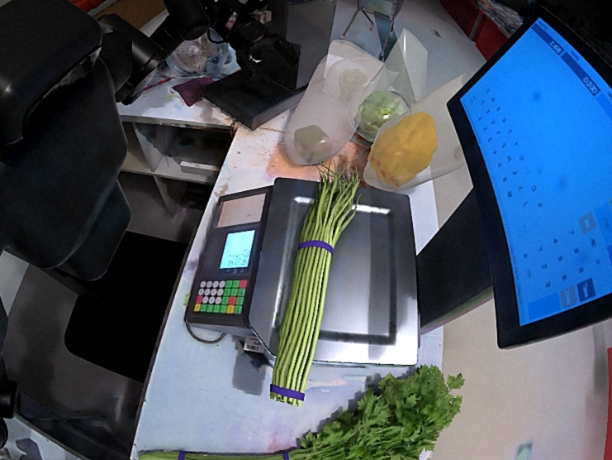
In terms of distance from the camera, does the magenta cloth at (188, 94) exceed point (174, 222)?
(1) No
(2) Yes
1
Which is closest to the camera between point (26, 438) and point (494, 431)?
(1) point (26, 438)
(2) point (494, 431)
1
Find the depth of point (445, 349).
(1) 1.368 m
(2) 0.886 m
1
Distance between point (414, 335) and the magenta cloth at (188, 94) please
(1) 1.019 m
(2) 0.558 m
1
Depth reading at point (25, 196)?
(1) 0.209 m
(2) 0.441 m
1
Hey, which is nearer the camera, point (414, 335) or point (514, 79)?
(1) point (514, 79)
(2) point (414, 335)
1
